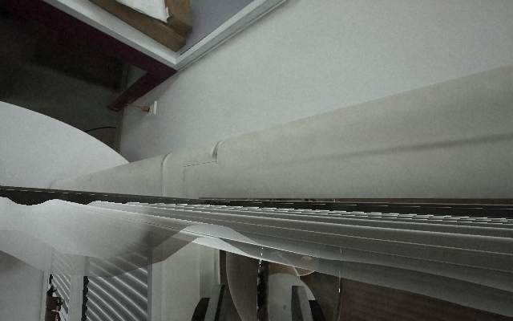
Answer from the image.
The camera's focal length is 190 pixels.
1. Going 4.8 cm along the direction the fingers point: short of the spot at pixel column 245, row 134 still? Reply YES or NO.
NO
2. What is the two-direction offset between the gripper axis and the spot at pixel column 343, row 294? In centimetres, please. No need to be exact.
The gripper should go 15 cm to the right and 21 cm down.
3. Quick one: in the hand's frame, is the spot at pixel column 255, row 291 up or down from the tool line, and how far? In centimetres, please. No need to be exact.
The up/down offset of the spot at pixel column 255, row 291 from the tool axis, in the gripper's frame, is 1 cm down.
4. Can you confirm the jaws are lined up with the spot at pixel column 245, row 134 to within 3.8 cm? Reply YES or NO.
NO
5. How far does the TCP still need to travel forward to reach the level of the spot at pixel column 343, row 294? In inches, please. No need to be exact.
That'd be 7 in.
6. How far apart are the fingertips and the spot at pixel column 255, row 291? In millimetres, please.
Something like 16 mm.
